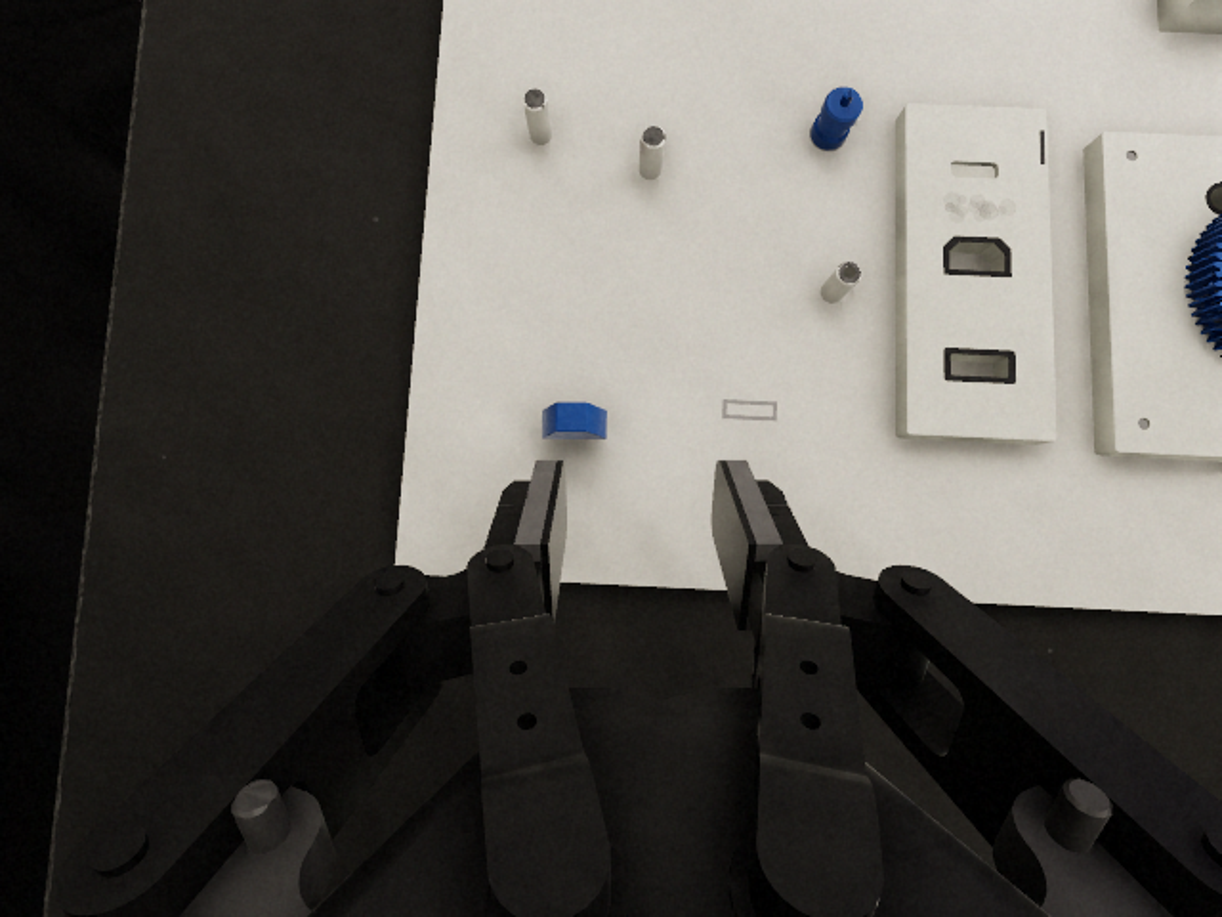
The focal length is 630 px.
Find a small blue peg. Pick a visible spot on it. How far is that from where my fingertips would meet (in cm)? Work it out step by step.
Where the fingertips would meet: pixel (640, 504), depth: about 15.4 cm
Small blue peg: pixel (831, 128), depth: about 20.9 cm
Ahead = object depth - fingertip depth = 20.9 - 15.4 = 5.5 cm
Right of the fingertips: about 6.6 cm
Down from the fingertips: about -12.0 cm
Straight-line distance = sqrt(ahead^2 + right^2 + down^2) = sqrt(5.5^2 + 6.6^2 + (-12.0)^2) = 14.8 cm
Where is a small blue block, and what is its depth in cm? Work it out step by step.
Pixel: (590, 417)
Edges: (542, 420), (606, 420)
Span in pixels = 606 - 542 = 64 px
Physical span: about 2.0 cm
Depth = focal length * physical span / span in pixels = 630 * 2.0 / 64 = 19.7 cm
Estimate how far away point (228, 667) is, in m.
0.208
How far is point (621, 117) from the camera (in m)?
0.222
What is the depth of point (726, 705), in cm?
8.9
